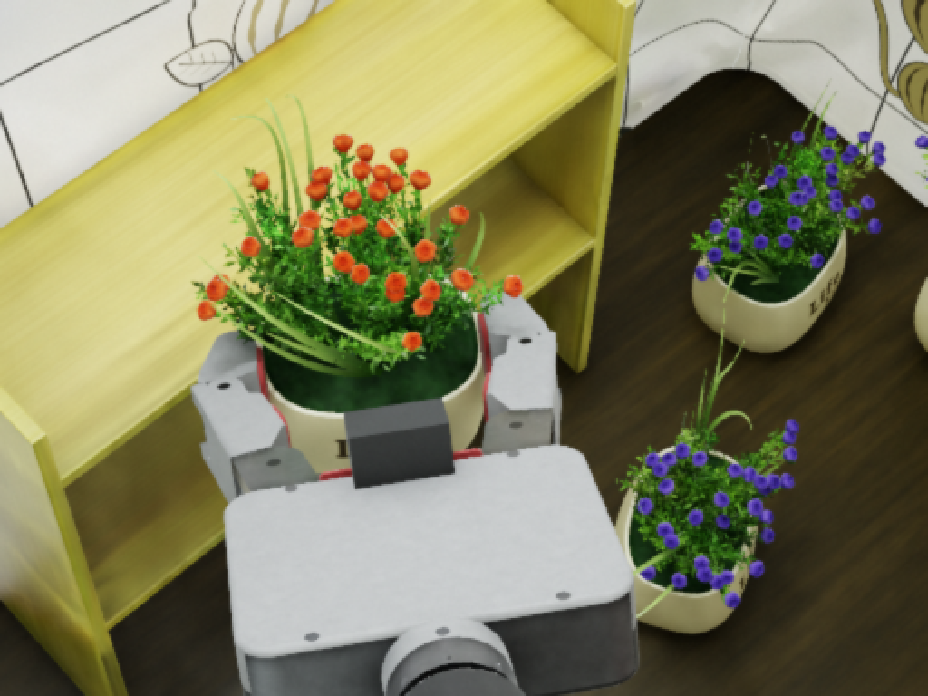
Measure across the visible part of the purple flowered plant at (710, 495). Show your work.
Real span ~ 9.3 cm
Opposite edges: (649, 453), (773, 539)
Apparent span = sqrt((773 - 649)**2 + (539 - 453)**2) = 151 px
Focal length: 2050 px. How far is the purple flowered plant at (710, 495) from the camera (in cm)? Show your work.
Distance from the camera = focal length * real span / apparent span = 2050 * 9.3 / 151 = 126.3 cm
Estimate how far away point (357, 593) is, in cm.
74.0
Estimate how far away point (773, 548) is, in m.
1.385
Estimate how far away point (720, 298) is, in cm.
142.1
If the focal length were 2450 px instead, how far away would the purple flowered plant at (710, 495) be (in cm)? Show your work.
Distance from the camera = focal length * real span / apparent span = 2450 * 9.3 / 151 = 150.9 cm
